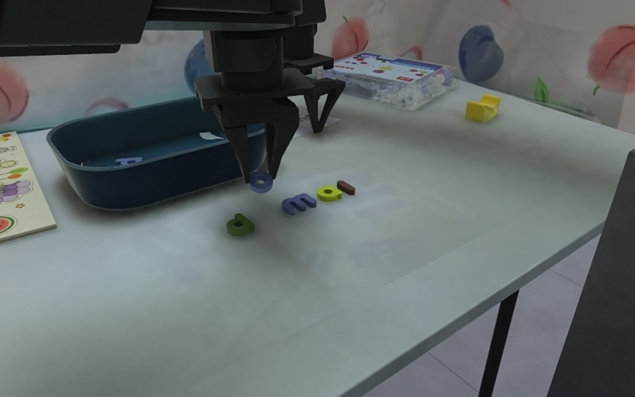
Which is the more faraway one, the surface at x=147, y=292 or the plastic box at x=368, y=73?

plastic box at x=368, y=73

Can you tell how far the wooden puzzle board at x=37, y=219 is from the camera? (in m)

0.539

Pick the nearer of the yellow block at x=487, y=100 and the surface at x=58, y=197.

surface at x=58, y=197

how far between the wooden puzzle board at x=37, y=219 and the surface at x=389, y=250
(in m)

0.357

